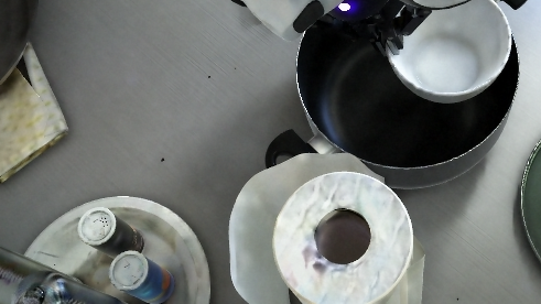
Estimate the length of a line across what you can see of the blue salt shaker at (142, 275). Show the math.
Actual size ≈ 4.2 cm
Edges: (132, 296), (150, 259)
Apparent size = √((150 − 132)² + (296 − 259)²) = 41 px
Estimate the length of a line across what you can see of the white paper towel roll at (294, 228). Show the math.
Actual size ≈ 14.2 cm
Edges: (229, 228), (411, 228)
Apparent size = 411 − 229 = 182 px
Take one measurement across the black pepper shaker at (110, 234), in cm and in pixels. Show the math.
Actual size ≈ 3.9 cm
Edges: (100, 251), (121, 219)
Apparent size = √((121 − 100)² + (251 − 219)²) = 38 px
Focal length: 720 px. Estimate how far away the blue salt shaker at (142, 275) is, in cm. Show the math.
Distance = focal length × actual size ÷ apparent size = 720 × 4.2 ÷ 41 = 73.8 cm
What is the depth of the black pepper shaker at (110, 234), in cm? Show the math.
Distance = focal length × actual size ÷ apparent size = 720 × 3.9 ÷ 38 = 73.9 cm
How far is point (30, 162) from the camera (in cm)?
88.5
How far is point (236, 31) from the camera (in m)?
0.939
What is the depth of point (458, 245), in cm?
80.4
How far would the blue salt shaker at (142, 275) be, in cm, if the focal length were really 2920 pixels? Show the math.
Distance = focal length × actual size ÷ apparent size = 2920 × 4.2 ÷ 41 = 299.1 cm
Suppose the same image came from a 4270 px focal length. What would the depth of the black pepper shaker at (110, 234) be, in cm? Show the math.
Distance = focal length × actual size ÷ apparent size = 4270 × 3.9 ÷ 38 = 438.2 cm
